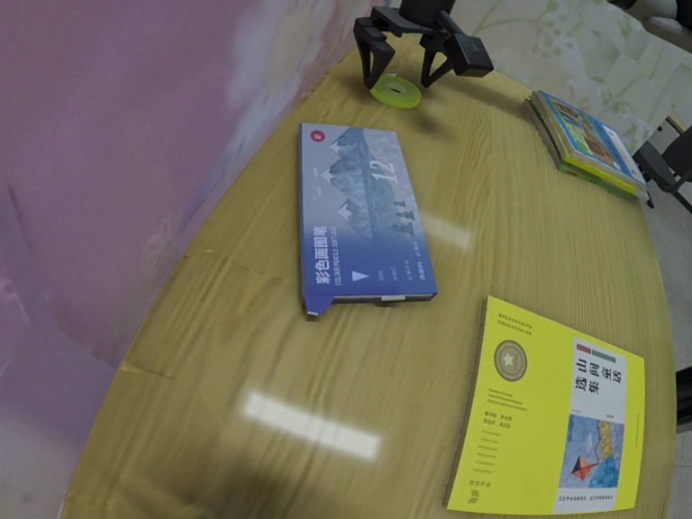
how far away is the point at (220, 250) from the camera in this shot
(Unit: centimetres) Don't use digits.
Twenty-four centimetres
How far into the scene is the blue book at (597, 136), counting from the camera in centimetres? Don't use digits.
Forty-two centimetres
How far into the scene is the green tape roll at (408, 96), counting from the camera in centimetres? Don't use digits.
Thirty-eight centimetres
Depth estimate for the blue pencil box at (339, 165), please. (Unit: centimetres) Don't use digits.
Twenty-nine centimetres
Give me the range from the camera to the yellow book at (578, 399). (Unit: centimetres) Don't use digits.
Twenty-two centimetres
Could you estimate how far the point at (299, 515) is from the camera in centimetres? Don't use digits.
Sixteen centimetres
